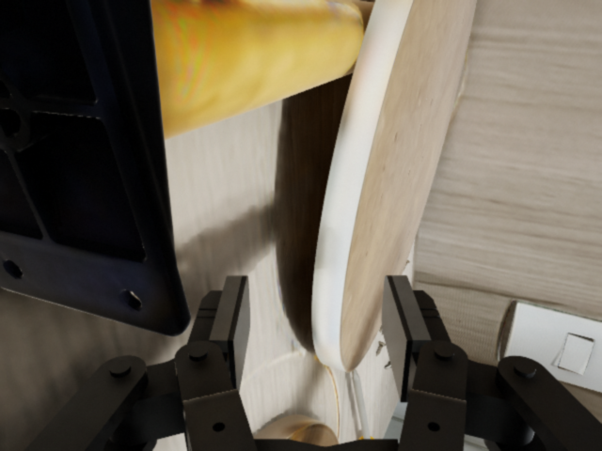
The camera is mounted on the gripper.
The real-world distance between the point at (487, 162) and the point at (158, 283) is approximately 41 cm.
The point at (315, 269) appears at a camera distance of 22 cm.
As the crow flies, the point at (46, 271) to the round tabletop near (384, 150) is 15 cm.
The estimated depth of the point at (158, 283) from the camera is 9 cm.
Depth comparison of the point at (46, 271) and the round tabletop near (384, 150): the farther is the round tabletop near (384, 150).
